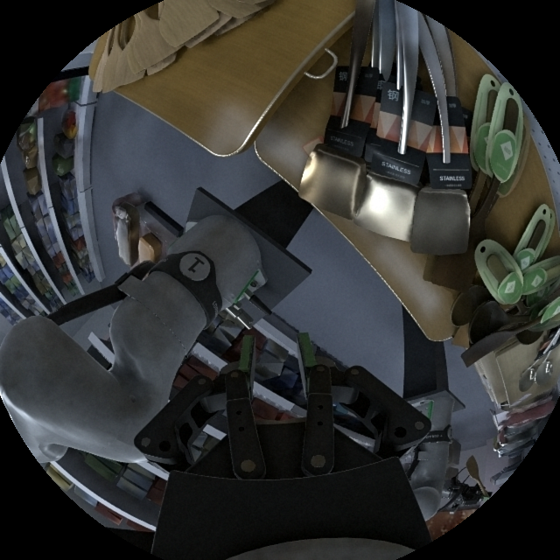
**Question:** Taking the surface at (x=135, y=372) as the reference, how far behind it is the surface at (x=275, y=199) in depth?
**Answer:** 33 cm.

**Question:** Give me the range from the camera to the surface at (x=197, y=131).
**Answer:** 25 cm.

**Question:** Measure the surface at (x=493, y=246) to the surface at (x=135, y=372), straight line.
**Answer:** 50 cm.

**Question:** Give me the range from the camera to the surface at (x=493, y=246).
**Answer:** 19 cm.

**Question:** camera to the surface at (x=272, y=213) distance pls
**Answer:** 47 cm.

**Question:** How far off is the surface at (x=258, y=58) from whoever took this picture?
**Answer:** 15 cm.

